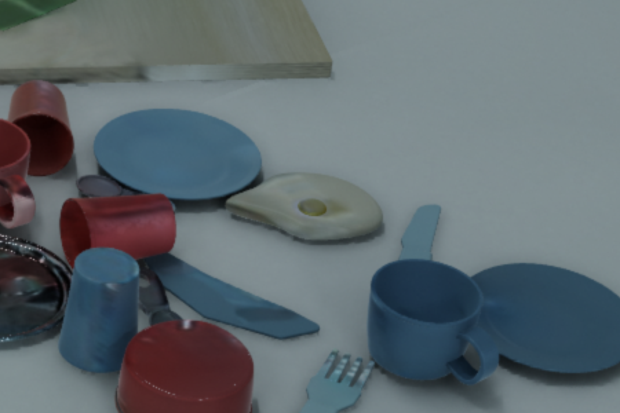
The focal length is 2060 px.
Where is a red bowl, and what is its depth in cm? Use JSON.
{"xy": [177, 391], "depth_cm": 99.5}
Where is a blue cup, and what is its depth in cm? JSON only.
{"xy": [430, 310], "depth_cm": 110.1}
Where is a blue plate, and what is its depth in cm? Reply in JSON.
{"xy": [536, 304], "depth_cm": 113.7}
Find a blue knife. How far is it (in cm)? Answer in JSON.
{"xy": [273, 321], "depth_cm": 109.7}
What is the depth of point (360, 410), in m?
1.048
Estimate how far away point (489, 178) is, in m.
1.246
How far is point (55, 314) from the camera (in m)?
1.081
